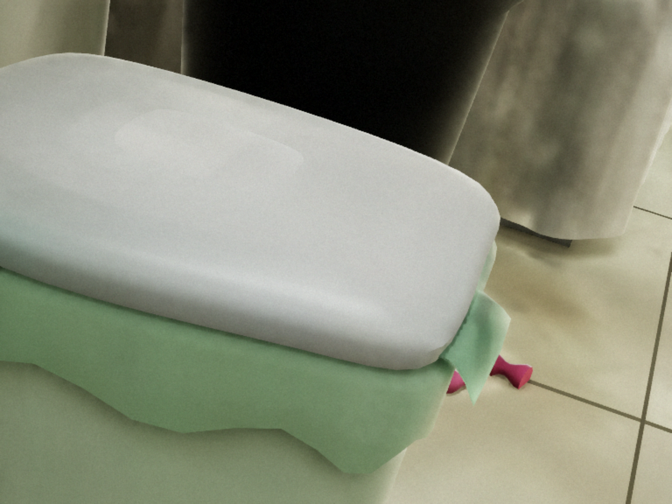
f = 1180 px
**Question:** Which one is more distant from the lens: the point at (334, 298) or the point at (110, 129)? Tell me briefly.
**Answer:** I think the point at (110, 129).

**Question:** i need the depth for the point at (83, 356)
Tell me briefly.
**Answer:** It's roughly 500 mm from the lens.

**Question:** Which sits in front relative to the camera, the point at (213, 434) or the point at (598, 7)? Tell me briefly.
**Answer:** The point at (213, 434), it seems.

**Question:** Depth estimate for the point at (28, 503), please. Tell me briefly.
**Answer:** About 562 mm from the camera.

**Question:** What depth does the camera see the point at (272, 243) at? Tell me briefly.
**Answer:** Its depth is about 507 mm.

